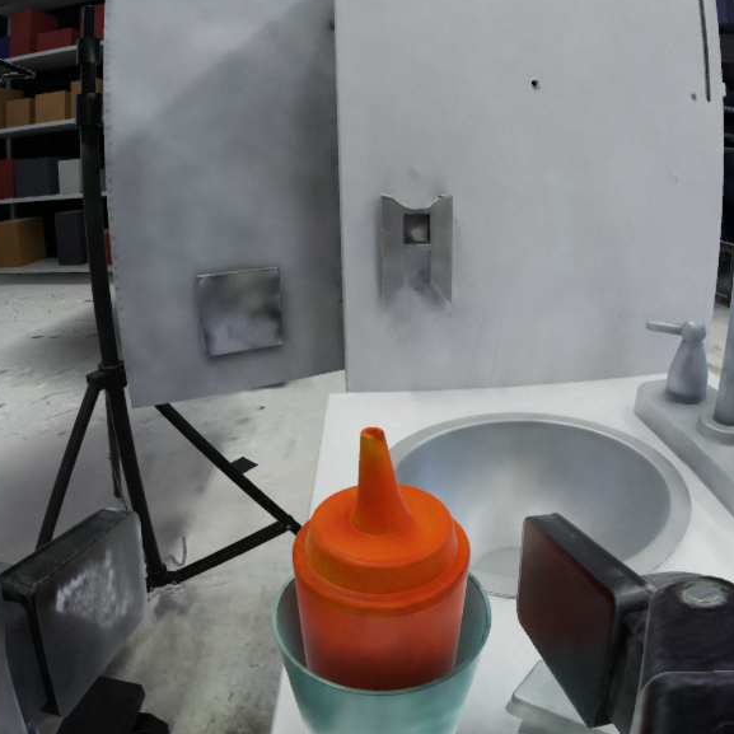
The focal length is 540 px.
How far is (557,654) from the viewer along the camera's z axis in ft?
0.244

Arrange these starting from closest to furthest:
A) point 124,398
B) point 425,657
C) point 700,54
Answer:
point 425,657, point 700,54, point 124,398

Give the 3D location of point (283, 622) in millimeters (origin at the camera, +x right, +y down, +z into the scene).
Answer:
(-18, 60, 116)

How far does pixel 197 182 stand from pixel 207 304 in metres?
0.123

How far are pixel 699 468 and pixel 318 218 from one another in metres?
0.449

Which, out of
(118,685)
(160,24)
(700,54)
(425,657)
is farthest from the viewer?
(118,685)

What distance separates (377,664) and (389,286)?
10.57 inches

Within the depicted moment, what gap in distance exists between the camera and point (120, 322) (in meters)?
0.505

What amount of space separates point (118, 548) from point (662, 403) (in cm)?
31.7

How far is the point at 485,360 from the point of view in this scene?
14.99 inches

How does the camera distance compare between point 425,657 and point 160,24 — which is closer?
point 425,657

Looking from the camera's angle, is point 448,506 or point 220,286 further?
point 220,286

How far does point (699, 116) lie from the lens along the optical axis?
314 mm

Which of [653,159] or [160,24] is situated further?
[160,24]

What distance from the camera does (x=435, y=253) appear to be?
0.333 m

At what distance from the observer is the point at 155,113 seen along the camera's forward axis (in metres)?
0.452

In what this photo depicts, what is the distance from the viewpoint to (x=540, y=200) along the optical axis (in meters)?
0.339

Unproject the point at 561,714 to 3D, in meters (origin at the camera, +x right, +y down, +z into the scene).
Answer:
(0.051, 0.095, 0.121)

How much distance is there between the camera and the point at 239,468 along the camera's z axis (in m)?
1.119

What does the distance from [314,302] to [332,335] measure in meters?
0.047

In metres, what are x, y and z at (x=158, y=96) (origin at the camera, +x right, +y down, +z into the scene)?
(-0.202, -0.252, 0.446)

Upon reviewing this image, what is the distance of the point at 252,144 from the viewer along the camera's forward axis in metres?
0.508

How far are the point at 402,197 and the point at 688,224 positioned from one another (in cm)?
21.7
